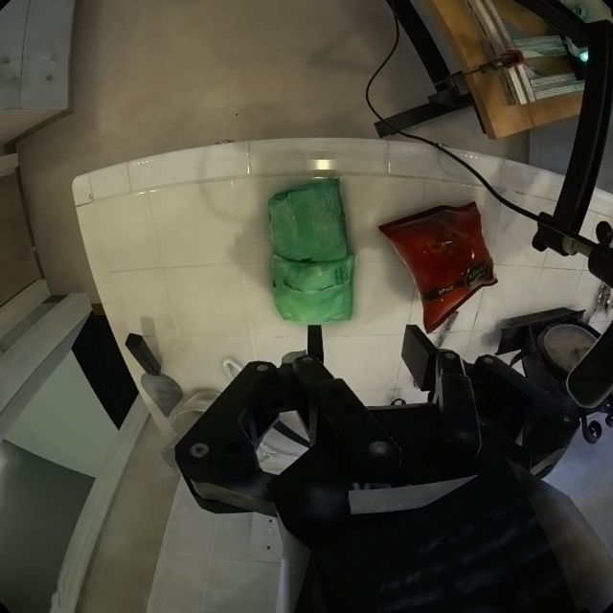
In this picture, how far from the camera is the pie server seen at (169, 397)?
Approx. 47.7 centimeters.
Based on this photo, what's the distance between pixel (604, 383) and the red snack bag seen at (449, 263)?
Approx. 19.3 centimeters.
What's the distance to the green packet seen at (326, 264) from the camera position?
Approx. 33.6 centimeters.
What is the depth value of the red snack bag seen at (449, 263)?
Approx. 27.4 centimeters.
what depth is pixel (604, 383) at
Approx. 10.8 centimeters.
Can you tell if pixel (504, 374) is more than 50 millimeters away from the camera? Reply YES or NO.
YES.
